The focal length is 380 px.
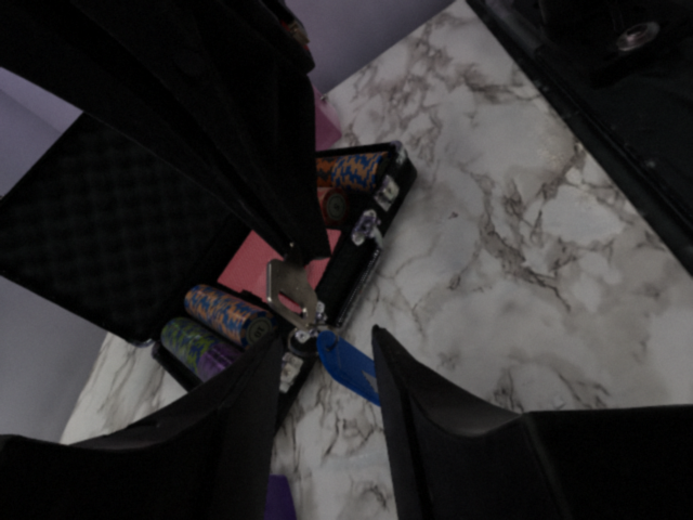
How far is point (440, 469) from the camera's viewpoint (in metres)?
0.063

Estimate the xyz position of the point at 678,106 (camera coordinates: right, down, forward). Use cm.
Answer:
(22.7, -10.5, 26.1)

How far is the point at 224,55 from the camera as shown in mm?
138

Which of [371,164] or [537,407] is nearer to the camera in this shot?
[537,407]

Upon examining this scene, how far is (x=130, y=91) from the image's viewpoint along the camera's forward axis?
0.116m

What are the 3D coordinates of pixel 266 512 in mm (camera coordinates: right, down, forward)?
(-51, 162, 244)

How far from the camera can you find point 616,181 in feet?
0.906

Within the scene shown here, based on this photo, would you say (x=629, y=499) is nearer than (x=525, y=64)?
Yes

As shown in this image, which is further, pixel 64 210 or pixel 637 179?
pixel 64 210

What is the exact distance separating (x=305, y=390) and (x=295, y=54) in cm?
25.2

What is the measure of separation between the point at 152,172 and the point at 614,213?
464 mm

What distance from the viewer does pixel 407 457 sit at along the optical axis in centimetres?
8.2

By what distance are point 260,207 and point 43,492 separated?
11.5cm

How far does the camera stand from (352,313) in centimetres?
33.6

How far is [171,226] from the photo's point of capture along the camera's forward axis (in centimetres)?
45.8

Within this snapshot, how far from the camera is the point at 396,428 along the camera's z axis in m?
0.095

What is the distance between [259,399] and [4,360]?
633mm
